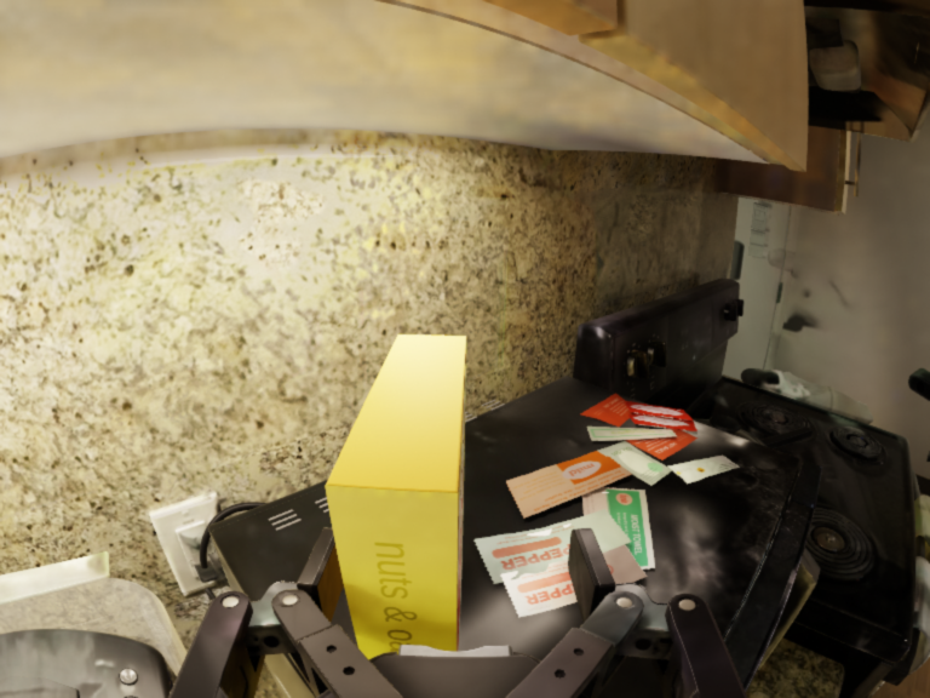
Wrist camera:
What's the approach distance from the fingertips to the packet seen at (635, 522)?
A. 29.7 cm
B. 13.6 cm
B. 13.6 cm
What's the approach distance from the fingertips to the point at (780, 80)?
A. 47.8 cm
B. 11.4 cm
C. 18.4 cm
D. 29.6 cm
B. 11.4 cm
What's the approach distance from the fingertips to the point at (277, 560)?
A. 9.0 cm
B. 4.3 cm
A. 9.0 cm
